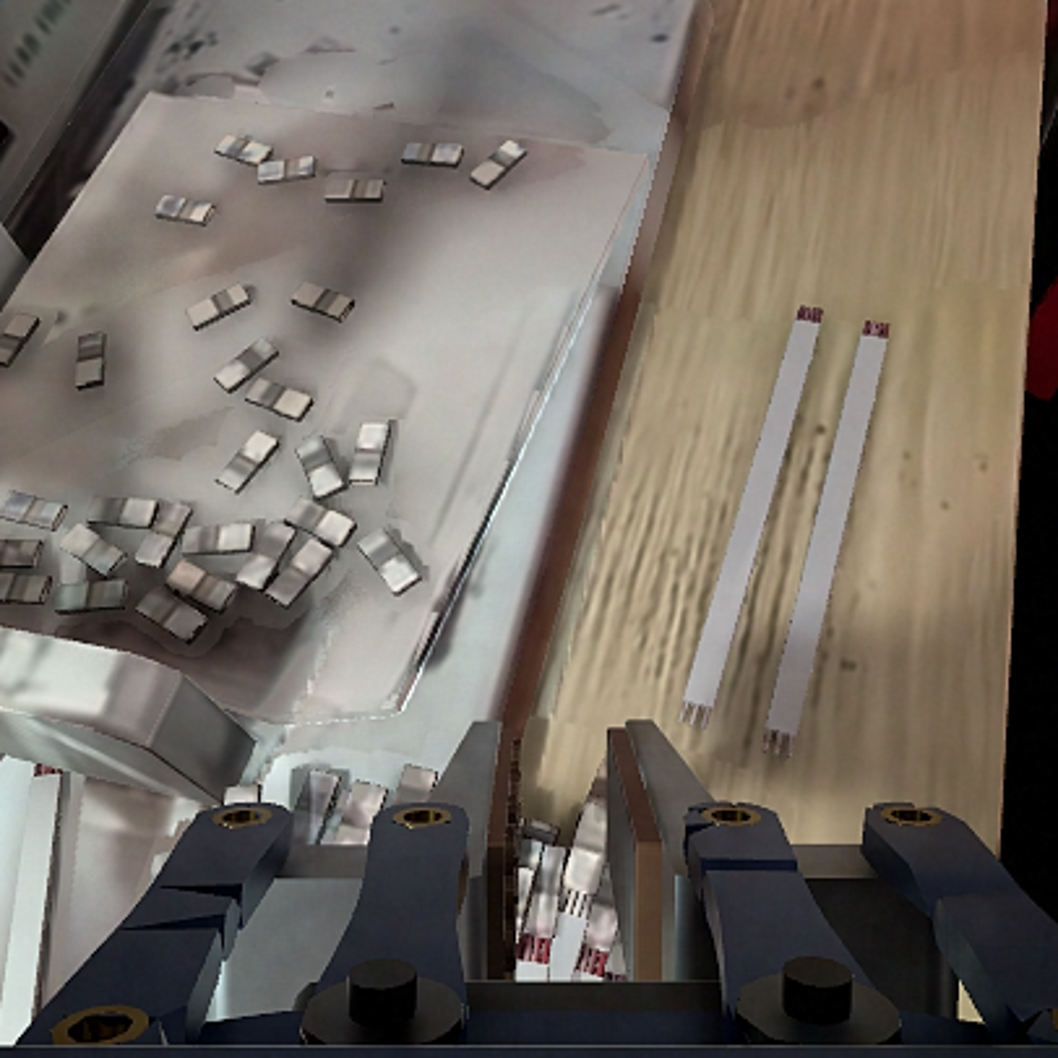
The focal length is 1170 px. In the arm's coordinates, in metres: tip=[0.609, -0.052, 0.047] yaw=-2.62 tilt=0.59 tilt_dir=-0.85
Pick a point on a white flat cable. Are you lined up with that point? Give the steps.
White flat cable: pixel (29, 970)
Where the gripper would land: (583, 845)
Offset right in the image ~ -0.104 m
Offset up in the image ~ -0.018 m
Image right, in the arm's axes = (cos(yaw), sin(yaw)) = (cos(-2.62), sin(-2.62)) = (-0.867, -0.498)
Image up, in the arm's axes = (-sin(yaw), cos(yaw)) = (0.498, -0.867)
Move = offset right * image right + offset up * image up = -0.104 * (-0.867, -0.498) + (-0.018) * (0.498, -0.867) = (0.081, 0.067) m
Target = tip + move = (0.609, -0.052) + (0.081, 0.067) = (0.690, 0.015) m
Length of the move = sqrt(0.081**2 + 0.067**2) = 0.105 m
Lined up (within 0.02 m)? 0.105 >= 0.02, so no
